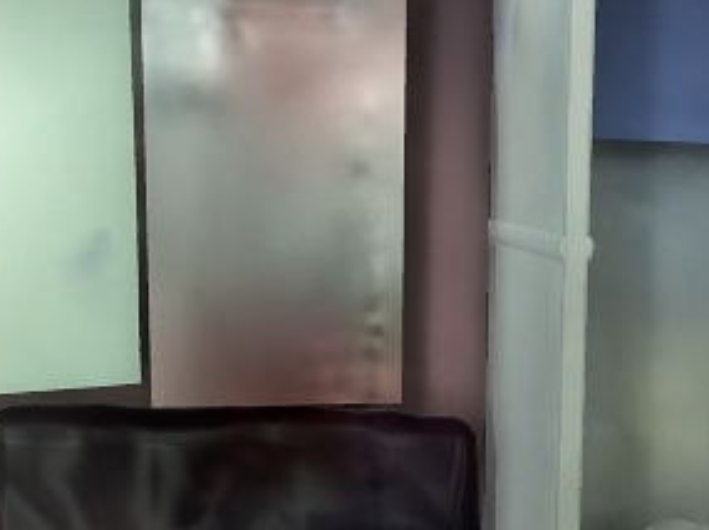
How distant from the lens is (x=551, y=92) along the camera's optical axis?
9.2 cm

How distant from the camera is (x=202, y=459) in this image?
12.2cm

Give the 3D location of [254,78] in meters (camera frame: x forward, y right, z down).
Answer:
(0.118, -0.010, -0.018)

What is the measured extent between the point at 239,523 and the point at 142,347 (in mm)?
22

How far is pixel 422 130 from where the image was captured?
5.07 inches

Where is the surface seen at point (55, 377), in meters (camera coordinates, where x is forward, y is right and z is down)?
(0.124, -0.030, 0.011)

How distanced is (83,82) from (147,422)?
3.4 centimetres

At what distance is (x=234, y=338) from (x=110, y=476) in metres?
0.019

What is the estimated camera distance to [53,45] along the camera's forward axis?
121 millimetres

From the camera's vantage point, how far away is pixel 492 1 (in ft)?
0.424

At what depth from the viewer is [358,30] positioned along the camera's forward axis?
0.388 feet

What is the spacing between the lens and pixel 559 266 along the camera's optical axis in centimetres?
8.7

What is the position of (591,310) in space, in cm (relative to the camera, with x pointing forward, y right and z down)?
(13.7, 2.6, 0.5)

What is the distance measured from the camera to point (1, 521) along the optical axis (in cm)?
12.2

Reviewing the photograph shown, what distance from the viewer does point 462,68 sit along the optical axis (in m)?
0.128

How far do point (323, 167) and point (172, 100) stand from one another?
0.016 meters
